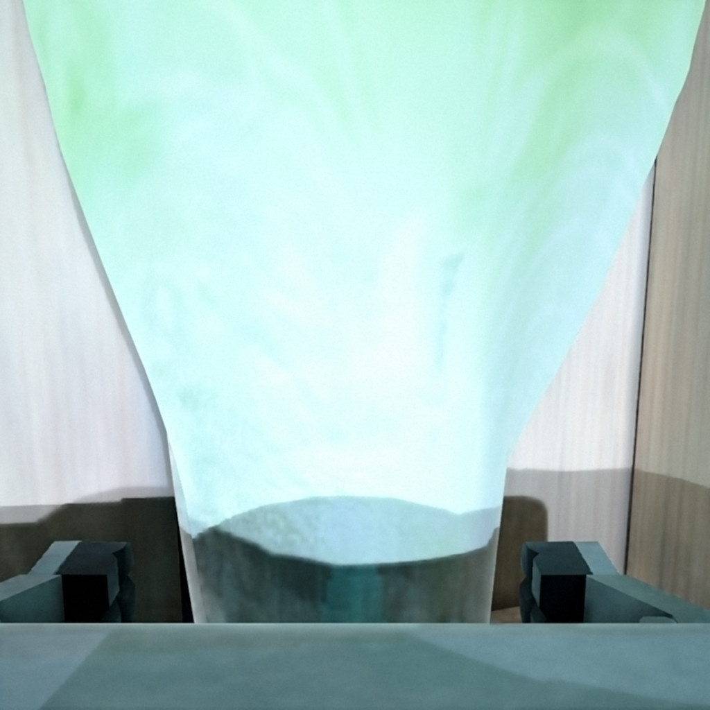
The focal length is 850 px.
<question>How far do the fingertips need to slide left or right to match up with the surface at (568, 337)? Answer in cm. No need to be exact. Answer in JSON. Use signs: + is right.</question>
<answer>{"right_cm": 5}</answer>
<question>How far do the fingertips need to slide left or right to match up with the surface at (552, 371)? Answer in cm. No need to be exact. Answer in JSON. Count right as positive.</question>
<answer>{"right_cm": 5}</answer>
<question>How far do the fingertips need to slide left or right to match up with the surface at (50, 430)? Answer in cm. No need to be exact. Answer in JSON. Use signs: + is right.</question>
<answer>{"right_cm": -7}</answer>
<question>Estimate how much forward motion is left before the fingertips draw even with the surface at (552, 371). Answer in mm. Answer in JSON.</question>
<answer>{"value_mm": 24}</answer>
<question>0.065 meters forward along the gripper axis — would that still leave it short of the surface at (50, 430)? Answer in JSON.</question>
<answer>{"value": false}</answer>
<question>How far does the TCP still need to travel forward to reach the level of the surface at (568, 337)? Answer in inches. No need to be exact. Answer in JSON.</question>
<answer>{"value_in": 1}</answer>
